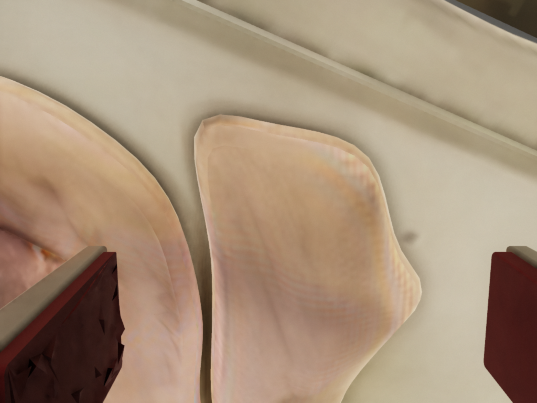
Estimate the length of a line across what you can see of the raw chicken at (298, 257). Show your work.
Real size ≈ 4.7 cm
Edge pixels: (211, 263), (401, 250)
Size in the image = sqrt((401 - 211)^2 + (263 - 250)^2) = 190 px
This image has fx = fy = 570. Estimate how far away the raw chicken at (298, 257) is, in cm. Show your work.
Distance from the camera = focal length * real size / size in the image = 570 * 4.7 / 190 = 14.1 cm
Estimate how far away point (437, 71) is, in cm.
13.7
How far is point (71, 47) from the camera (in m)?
0.126
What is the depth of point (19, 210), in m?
0.124
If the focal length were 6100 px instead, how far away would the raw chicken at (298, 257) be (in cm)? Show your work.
Distance from the camera = focal length * real size / size in the image = 6100 * 4.7 / 190 = 150.9 cm
